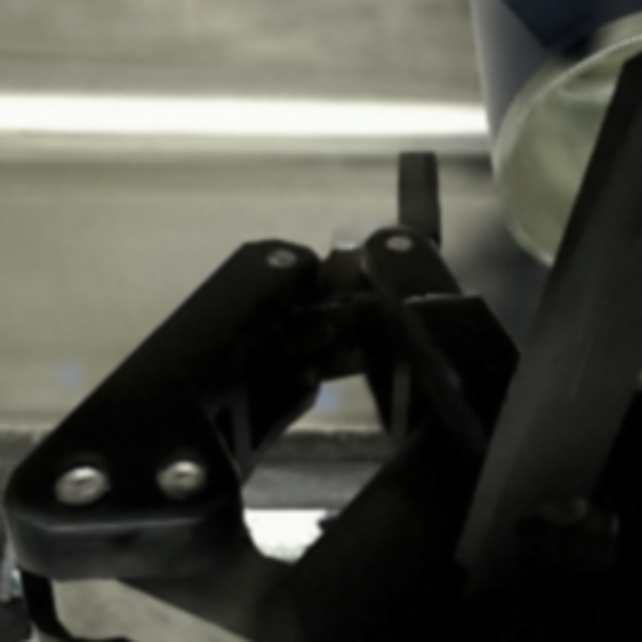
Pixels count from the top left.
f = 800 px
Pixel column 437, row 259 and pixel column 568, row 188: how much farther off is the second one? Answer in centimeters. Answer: Pixel column 568, row 188 is farther by 12.7 cm.
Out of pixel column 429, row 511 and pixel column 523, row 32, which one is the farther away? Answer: Pixel column 523, row 32, I'd say.
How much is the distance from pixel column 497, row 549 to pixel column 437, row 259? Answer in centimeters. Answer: 5.4 cm
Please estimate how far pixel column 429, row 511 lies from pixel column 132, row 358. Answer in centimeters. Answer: Around 4.2 cm.
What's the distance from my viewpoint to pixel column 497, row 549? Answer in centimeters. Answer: I'd estimate 7.8 cm.
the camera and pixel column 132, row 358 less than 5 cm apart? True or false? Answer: False.
